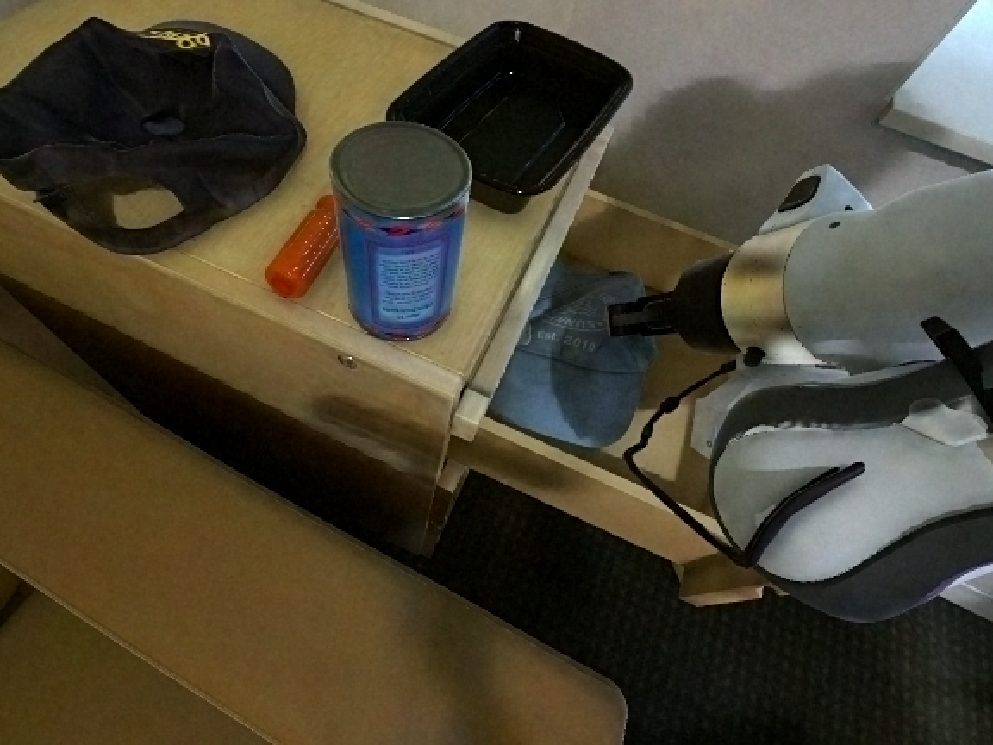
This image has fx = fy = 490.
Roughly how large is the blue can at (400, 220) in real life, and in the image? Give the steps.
Actual size ~ 13.1 cm
Edges: (400, 120), (400, 341)
Size in pixels = 341 - 120 = 221 px
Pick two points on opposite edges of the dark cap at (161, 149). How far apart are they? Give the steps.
Actual size ~ 16.9 cm
Edges: (72, 31), (217, 222)
Size in pixels = sqrt((217 - 72)**2 + (222 - 31)**2) = 240 px
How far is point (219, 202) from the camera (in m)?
0.364
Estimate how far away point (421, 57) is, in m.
0.507
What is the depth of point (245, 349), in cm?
40.6
